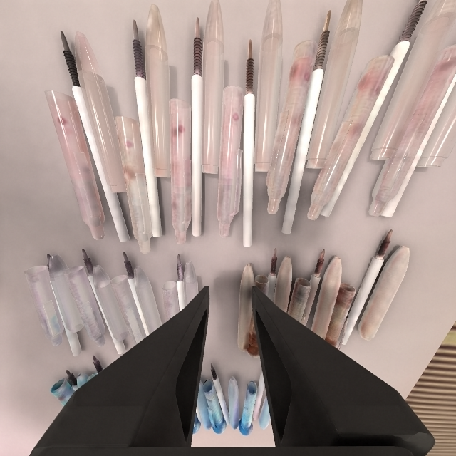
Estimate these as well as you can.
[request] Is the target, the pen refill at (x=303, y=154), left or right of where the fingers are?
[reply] right
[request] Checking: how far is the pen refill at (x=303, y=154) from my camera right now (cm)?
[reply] 8.4 centimeters
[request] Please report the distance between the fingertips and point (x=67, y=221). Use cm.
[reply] 12.8 centimeters
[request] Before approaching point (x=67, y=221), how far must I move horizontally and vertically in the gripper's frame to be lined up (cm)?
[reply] left: 11.7 centimeters and up: 5.1 centimeters
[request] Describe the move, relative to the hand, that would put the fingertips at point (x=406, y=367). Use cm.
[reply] right: 18.0 centimeters, down: 10.3 centimeters and forward: 1.0 centimeters
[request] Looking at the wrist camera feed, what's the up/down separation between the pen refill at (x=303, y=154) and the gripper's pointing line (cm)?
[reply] up: 9.2 centimeters
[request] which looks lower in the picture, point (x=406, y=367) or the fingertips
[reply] point (x=406, y=367)
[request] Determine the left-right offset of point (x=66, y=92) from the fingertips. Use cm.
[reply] left: 9.1 centimeters
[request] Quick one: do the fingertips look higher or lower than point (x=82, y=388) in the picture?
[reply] higher
